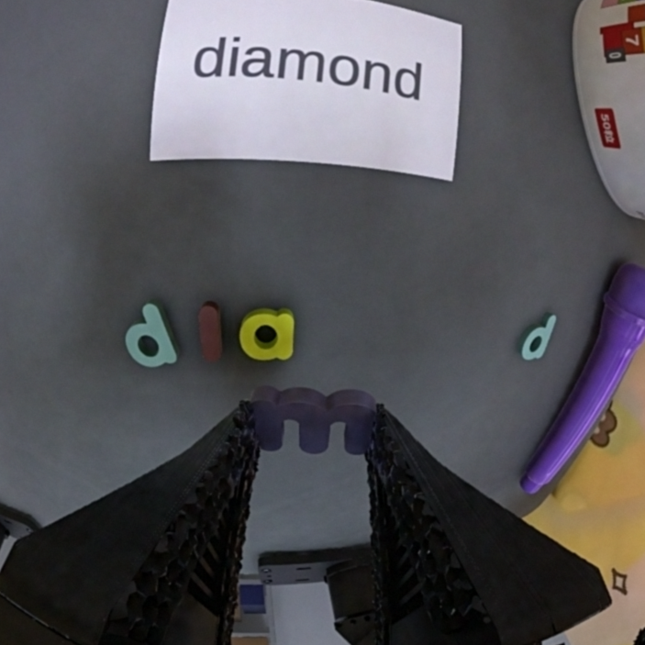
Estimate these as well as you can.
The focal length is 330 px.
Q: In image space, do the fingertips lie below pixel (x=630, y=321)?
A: Yes.
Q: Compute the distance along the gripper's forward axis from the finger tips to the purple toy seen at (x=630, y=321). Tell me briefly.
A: The purple toy: 64 mm.
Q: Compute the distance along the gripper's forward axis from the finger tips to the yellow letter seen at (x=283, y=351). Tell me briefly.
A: The yellow letter seen at (x=283, y=351): 56 mm.
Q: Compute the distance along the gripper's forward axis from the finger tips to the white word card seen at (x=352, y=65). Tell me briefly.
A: The white word card: 70 mm.
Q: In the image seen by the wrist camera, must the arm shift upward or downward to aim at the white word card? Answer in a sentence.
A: That's a move up.
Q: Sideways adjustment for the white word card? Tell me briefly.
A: Looks like 14 mm to the right.
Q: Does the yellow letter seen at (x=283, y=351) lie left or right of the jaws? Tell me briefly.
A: Left.
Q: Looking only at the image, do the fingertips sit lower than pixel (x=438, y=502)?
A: No.
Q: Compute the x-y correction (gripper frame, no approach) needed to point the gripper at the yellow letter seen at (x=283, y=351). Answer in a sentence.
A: The gripper should go 16 mm to the left and 13 mm down.
